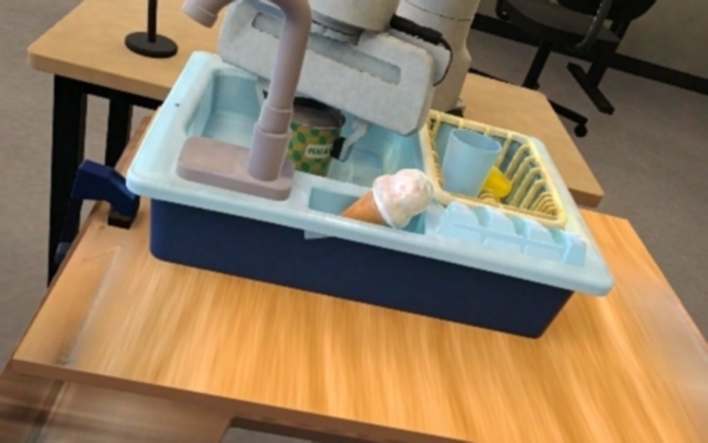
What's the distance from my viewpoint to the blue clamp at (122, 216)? About 556mm.
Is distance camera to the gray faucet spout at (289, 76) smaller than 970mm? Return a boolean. True
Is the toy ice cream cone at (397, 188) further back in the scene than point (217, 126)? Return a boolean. False
